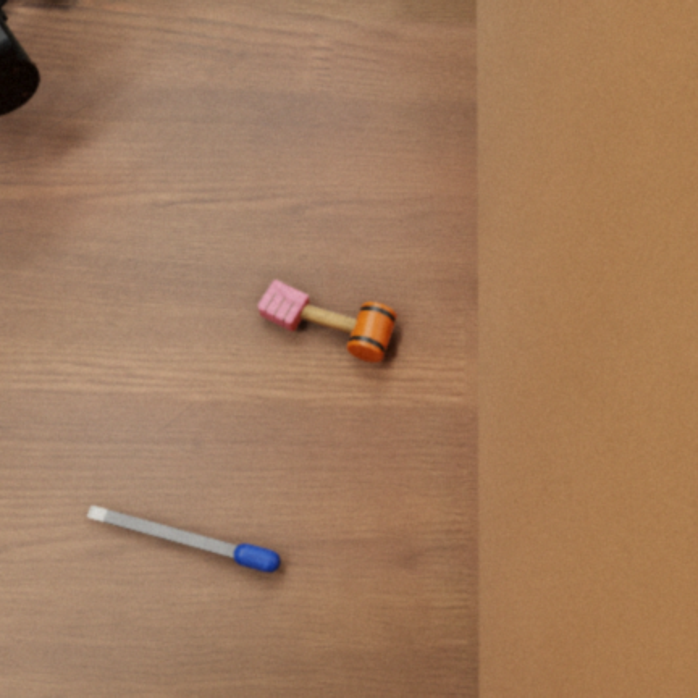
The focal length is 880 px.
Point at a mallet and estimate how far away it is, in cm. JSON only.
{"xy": [374, 341], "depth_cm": 65.0}
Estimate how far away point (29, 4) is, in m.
0.78
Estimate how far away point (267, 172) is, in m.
0.73
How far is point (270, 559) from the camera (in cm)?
60.0
